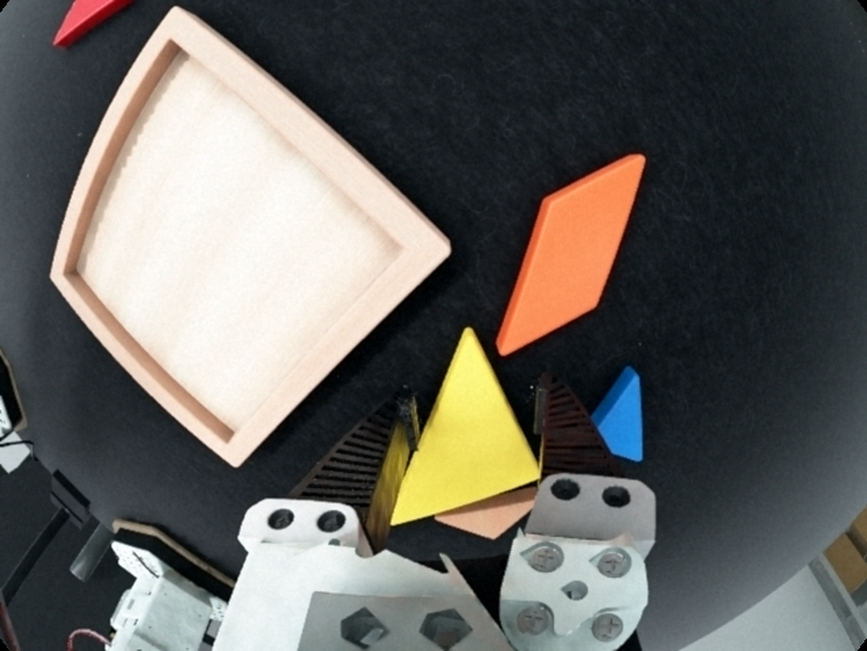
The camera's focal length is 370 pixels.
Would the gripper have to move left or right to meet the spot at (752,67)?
Right.
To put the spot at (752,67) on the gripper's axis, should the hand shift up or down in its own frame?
Up.
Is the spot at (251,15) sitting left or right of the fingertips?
Left.
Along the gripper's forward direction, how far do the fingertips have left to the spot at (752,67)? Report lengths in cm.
0.5 cm.
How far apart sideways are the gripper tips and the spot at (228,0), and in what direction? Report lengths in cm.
7.8 cm to the left.
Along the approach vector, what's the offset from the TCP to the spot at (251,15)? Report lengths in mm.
5 mm.
